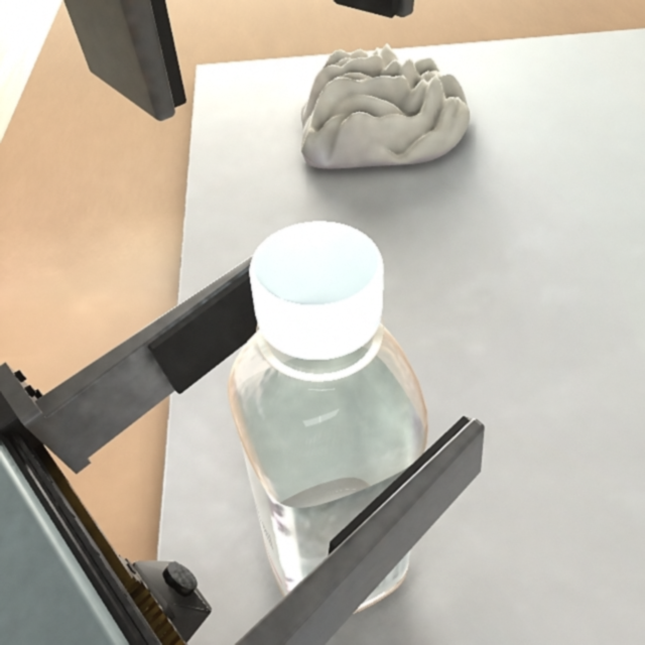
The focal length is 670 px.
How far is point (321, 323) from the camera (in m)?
0.177
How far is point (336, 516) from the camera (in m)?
0.230
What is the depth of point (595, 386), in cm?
38.8
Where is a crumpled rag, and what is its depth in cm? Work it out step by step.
Pixel: (414, 101)
Endpoints: (301, 109), (465, 100)
Size in pixels = sqrt((465 - 301)^2 + (109 - 100)^2) = 164 px
Physical size: about 13.9 cm
Depth = focal length * physical size / size in pixels = 670 * 13.9 / 164 = 56.8 cm
